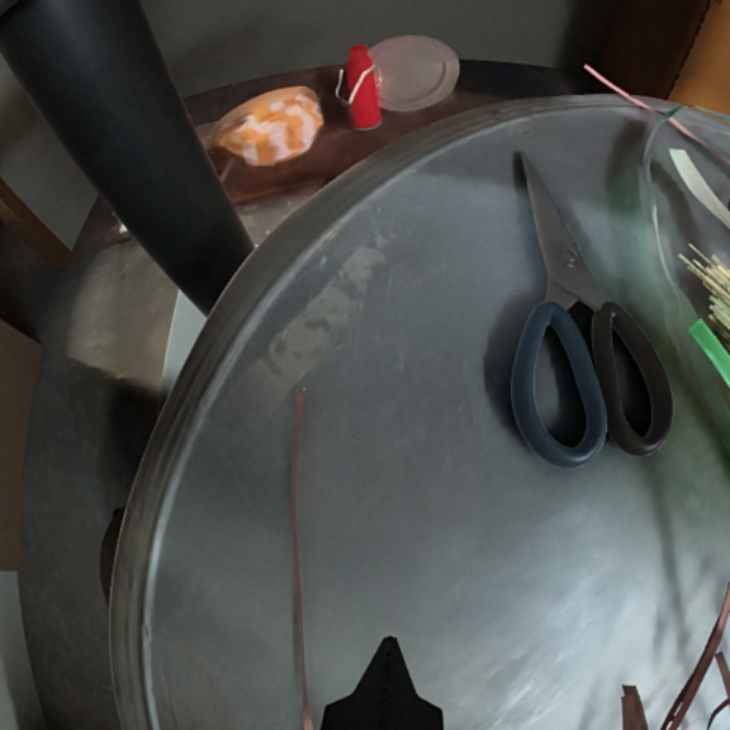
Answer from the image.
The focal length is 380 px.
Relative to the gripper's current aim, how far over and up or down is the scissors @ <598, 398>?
0.090 meters right and 0.063 meters up
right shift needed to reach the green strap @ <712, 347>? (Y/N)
Y
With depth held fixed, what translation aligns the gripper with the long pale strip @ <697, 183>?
0.224 meters right and 0.212 meters up
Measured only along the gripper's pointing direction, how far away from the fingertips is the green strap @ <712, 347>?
about 0.059 meters
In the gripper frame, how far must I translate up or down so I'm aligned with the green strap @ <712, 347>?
0.087 meters up
